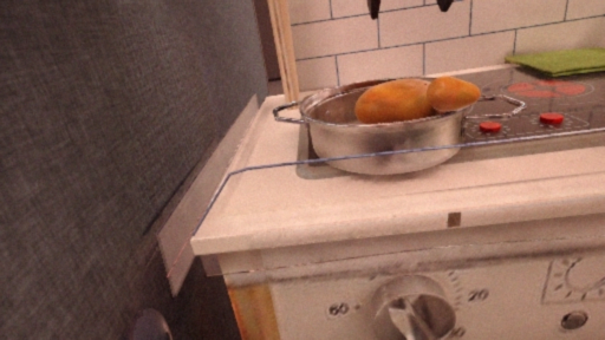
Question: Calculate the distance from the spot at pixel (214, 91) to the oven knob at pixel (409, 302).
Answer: 16.0 in

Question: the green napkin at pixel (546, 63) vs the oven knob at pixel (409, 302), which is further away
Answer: The green napkin

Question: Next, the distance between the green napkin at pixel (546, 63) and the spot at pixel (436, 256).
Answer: 10.4 in

